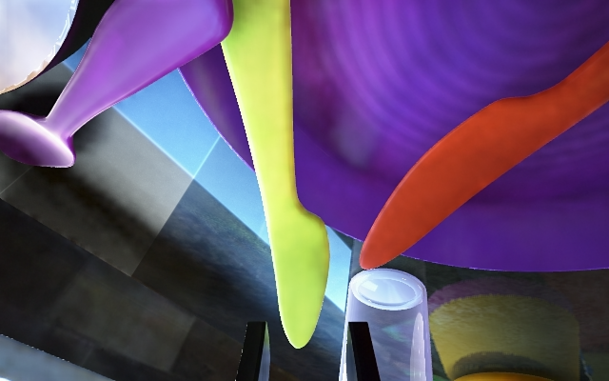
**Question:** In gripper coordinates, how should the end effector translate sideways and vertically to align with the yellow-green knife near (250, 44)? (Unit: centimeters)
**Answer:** Left: 1.5 centimeters, up: 10.0 centimeters.

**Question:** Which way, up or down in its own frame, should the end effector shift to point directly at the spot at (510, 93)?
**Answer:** Up.

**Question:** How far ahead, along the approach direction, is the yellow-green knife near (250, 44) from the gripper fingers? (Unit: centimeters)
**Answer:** 0.8 centimeters.

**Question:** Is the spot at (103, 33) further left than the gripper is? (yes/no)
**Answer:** Yes.

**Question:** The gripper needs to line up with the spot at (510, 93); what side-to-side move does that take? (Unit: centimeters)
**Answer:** Right: 5.8 centimeters.

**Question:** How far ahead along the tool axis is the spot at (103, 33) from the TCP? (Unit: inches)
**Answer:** 0.2 inches.

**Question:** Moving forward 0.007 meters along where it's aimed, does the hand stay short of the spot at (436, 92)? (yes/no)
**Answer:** Yes.

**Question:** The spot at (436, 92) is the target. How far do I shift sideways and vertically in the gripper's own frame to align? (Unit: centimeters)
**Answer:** Right: 3.8 centimeters, up: 8.6 centimeters.

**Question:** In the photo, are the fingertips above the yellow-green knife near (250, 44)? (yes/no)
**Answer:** No.

